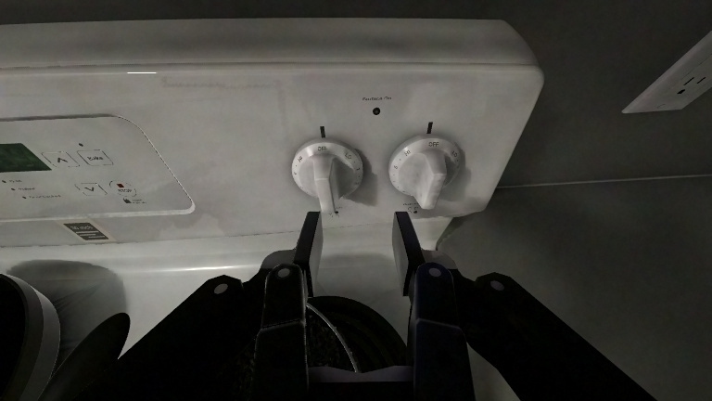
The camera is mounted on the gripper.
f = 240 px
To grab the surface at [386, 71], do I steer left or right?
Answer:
right
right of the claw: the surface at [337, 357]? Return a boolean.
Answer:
False
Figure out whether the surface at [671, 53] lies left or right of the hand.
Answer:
right
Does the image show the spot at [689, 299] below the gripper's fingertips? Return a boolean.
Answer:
True
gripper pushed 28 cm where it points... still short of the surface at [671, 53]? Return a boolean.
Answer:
False
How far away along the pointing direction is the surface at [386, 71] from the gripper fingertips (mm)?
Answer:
54
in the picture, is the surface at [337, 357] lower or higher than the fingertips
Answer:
Lower
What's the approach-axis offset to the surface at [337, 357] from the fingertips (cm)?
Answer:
4.1
